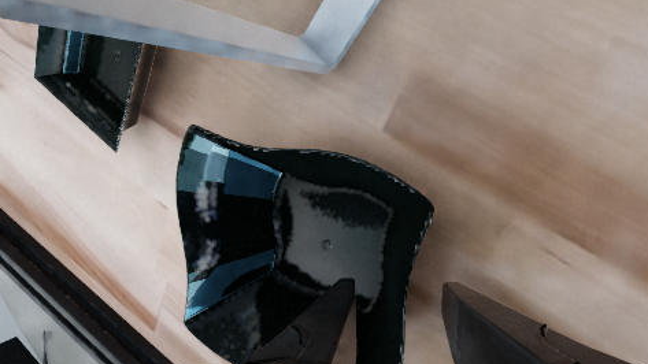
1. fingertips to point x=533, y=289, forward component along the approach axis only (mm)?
around 12 millimeters
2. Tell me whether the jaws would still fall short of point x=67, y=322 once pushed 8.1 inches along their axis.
no
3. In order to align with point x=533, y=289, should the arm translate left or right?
right
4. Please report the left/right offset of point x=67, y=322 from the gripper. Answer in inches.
7.7 inches to the left
